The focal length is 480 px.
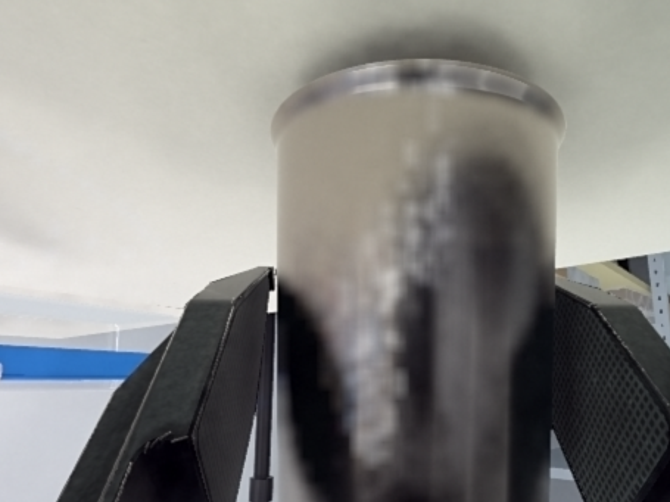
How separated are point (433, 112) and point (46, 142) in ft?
0.34

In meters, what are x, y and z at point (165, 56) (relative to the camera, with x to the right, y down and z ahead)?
(-0.031, -0.035, 0.095)

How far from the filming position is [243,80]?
0.330ft

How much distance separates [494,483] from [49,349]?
0.34 meters

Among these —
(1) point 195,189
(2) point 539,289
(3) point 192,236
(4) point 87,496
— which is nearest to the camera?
(4) point 87,496

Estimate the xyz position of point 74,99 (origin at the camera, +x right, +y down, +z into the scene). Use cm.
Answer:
(-5.4, -3.2, 11.0)

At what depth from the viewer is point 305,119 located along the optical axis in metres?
0.08

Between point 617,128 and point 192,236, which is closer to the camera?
point 617,128

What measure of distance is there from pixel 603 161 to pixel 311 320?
0.324 feet

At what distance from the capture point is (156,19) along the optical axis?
86 mm

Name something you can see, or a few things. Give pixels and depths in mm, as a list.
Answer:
- metal cup (464, 324): 69 mm

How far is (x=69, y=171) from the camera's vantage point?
146 mm

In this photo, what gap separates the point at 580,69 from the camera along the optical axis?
0.09 metres

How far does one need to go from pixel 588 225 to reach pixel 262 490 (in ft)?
1.90

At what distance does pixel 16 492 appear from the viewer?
0.63m

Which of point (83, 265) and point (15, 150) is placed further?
point (83, 265)

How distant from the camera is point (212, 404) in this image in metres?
0.06

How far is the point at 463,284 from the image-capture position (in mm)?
70
